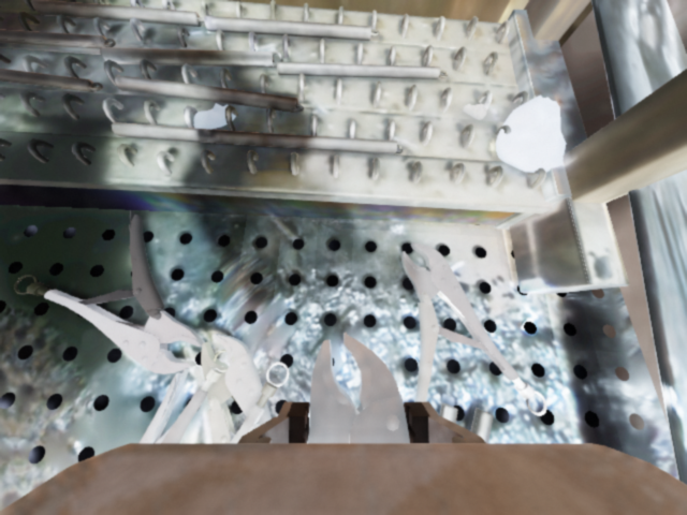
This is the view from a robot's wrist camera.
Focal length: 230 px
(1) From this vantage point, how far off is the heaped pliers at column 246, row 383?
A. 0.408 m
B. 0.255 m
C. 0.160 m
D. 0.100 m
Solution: B
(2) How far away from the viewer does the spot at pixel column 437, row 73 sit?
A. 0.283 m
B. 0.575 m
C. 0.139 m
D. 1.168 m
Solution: A
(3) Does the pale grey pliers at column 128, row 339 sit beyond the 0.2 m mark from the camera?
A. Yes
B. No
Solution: A
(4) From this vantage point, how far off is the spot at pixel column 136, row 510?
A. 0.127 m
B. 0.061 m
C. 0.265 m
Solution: B
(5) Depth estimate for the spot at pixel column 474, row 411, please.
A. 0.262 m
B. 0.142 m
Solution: A
